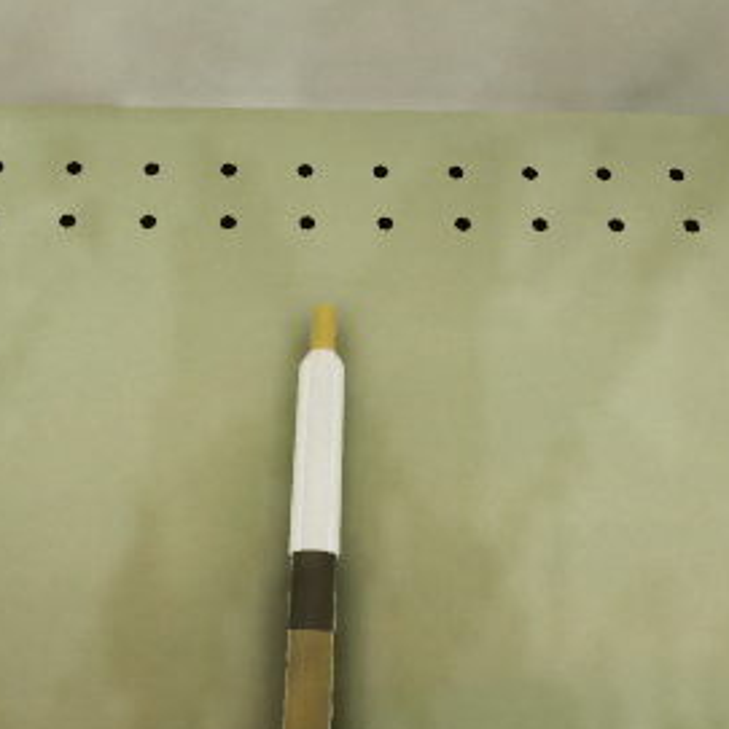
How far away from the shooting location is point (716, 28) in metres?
0.180

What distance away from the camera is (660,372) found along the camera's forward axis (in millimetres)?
154

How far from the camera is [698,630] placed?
0.122m

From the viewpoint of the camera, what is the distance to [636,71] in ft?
0.613

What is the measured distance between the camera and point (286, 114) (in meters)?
0.179

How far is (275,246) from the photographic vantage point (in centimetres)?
15.6

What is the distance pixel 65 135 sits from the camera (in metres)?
0.164

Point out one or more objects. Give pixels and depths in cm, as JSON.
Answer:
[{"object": "gold tipped pen", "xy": [308, 547], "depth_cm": 10.8}]

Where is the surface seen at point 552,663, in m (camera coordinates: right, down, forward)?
(0.036, 0.062, 0.114)

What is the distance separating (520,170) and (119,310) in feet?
0.367

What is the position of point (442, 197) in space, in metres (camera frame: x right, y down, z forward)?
(0.016, -0.038, 0.172)

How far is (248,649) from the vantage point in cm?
10.5
